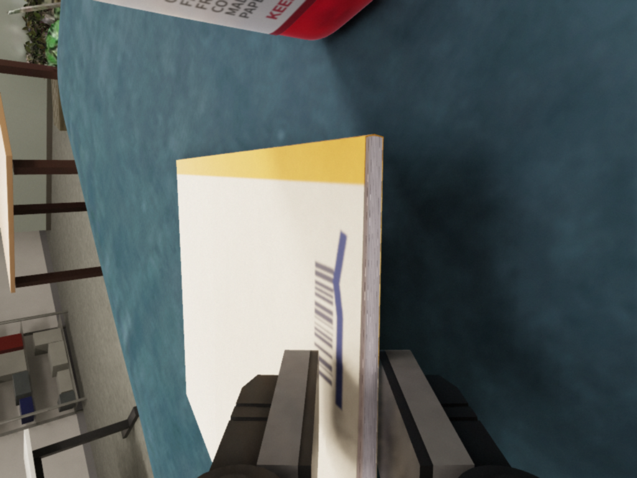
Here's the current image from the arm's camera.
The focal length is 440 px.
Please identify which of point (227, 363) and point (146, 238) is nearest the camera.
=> point (227, 363)
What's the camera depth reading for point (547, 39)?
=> around 9.4 centimetres
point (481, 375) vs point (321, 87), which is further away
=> point (321, 87)
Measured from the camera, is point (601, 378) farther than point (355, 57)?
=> no
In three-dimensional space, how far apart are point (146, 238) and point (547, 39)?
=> around 29.6 centimetres
